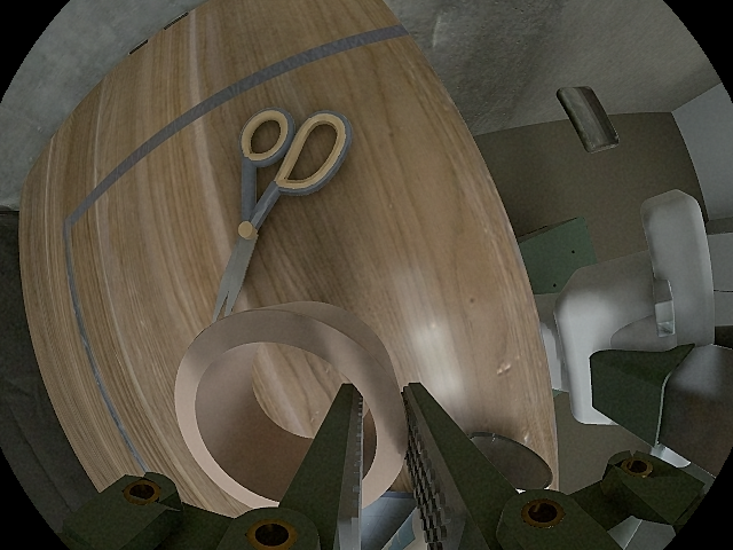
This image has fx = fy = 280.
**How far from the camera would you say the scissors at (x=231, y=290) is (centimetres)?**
It's 19.9 centimetres away.

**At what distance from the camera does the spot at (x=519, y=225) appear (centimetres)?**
The spot at (x=519, y=225) sits about 104.0 centimetres away.

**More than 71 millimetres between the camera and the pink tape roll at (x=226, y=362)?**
yes

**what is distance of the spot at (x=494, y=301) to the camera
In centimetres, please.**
Roughly 19.7 centimetres from the viewpoint.

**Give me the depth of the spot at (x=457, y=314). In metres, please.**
Estimated at 0.198 metres.

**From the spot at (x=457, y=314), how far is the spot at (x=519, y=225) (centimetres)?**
104.8 centimetres or so.

